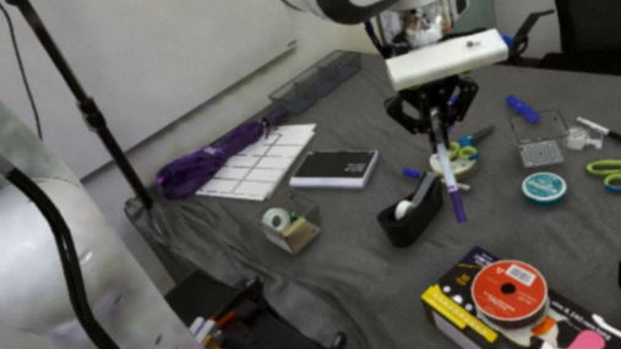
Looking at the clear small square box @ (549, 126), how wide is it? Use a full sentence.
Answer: A grasp on the clear small square box @ (549, 126) requires a jaw opening of about 11 centimetres.
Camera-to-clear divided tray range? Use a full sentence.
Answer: The clear divided tray lies at roughly 154 centimetres from the camera.
